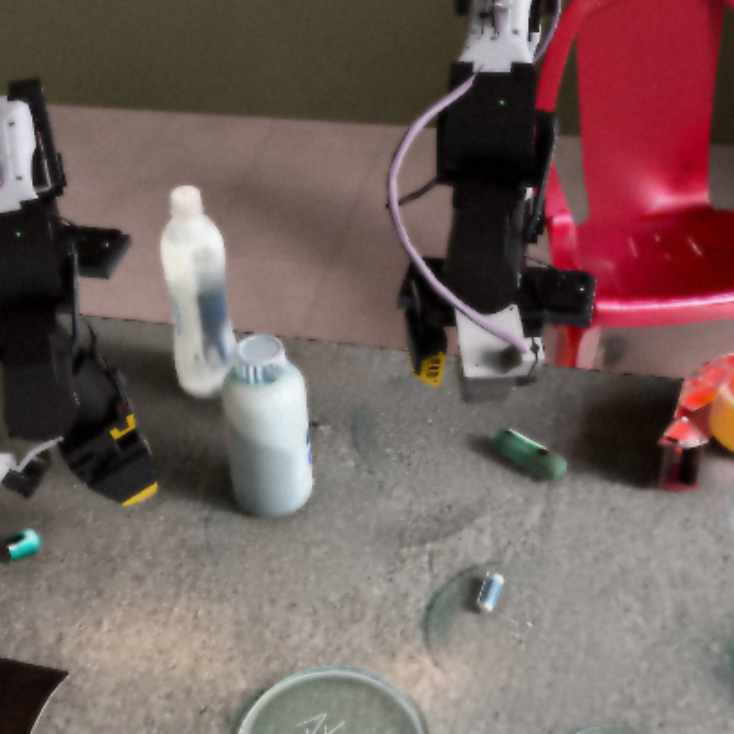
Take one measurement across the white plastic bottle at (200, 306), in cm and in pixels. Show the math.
Physical size ≈ 5.4 cm
Opposite edges: (173, 310), (227, 303)
Apparent size = √((227 − 173)² + (310 − 303)²) = 54 px
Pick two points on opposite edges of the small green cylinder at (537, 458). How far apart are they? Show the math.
Physical size ≈ 7.6 cm
Opposite edges: (494, 434), (564, 473)
Apparent size = √((564 − 494)² + (473 − 434)²) = 80 px
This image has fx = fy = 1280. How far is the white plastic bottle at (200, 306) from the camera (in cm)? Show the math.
Distance from the camera = focal length × physical size ÷ apparent size = 1280 × 5.4 ÷ 54 = 128.0 cm
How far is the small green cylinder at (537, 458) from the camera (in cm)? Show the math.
Distance from the camera = focal length × physical size ÷ apparent size = 1280 × 7.6 ÷ 80 = 121.6 cm
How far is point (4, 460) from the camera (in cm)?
108.6
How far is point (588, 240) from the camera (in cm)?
226.0
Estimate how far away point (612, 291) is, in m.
2.116
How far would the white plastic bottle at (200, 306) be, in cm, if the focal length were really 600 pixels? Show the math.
Distance from the camera = focal length × physical size ÷ apparent size = 600 × 5.4 ÷ 54 = 60.0 cm
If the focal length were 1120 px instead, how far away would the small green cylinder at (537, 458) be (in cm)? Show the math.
Distance from the camera = focal length × physical size ÷ apparent size = 1120 × 7.6 ÷ 80 = 106.4 cm
